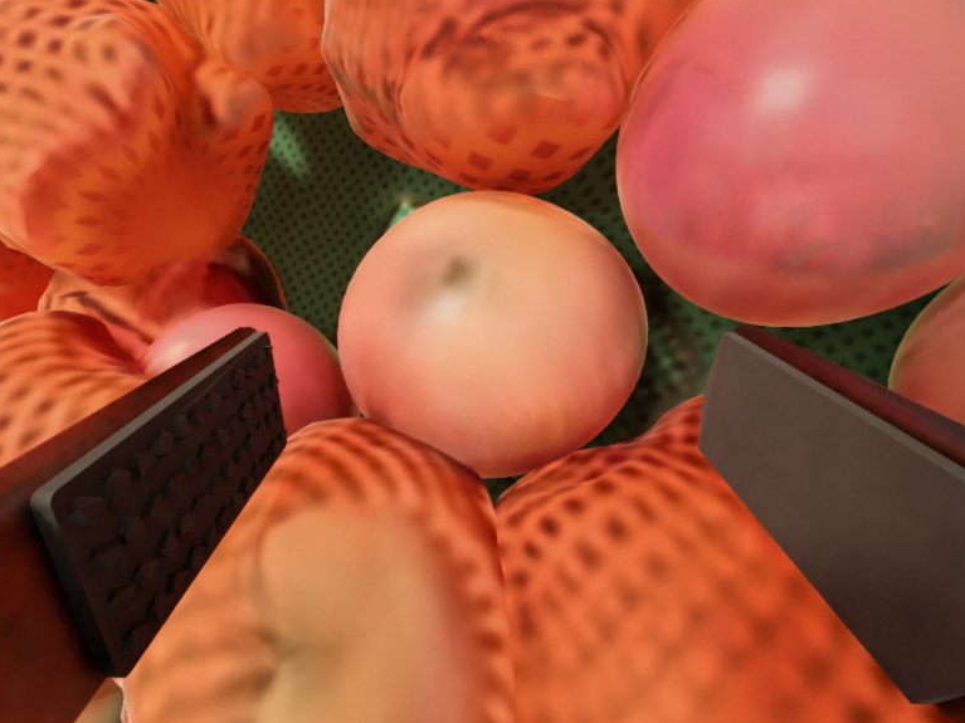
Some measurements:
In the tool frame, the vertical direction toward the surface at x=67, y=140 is up.
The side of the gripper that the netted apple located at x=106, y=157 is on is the left.
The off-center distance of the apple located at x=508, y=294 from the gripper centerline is 0.004 m right.
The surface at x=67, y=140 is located 0.116 m from the end effector's fingertips.
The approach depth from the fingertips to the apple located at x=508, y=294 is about 0.018 m.
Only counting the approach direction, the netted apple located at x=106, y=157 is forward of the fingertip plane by 0.042 m.
